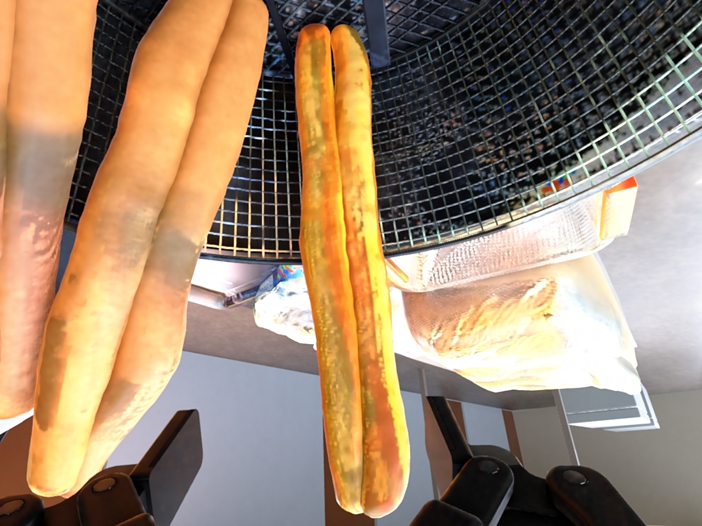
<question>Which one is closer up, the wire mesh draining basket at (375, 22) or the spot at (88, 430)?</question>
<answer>The spot at (88, 430) is closer.</answer>
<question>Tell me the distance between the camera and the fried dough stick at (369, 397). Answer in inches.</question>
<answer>10.5 inches, roughly.</answer>
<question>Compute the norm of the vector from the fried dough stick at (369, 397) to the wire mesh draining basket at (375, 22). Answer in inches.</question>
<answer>About 11.5 inches.</answer>
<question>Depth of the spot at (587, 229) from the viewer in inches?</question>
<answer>That's 17.4 inches.</answer>
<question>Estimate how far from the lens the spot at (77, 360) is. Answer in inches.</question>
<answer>About 9.0 inches.</answer>
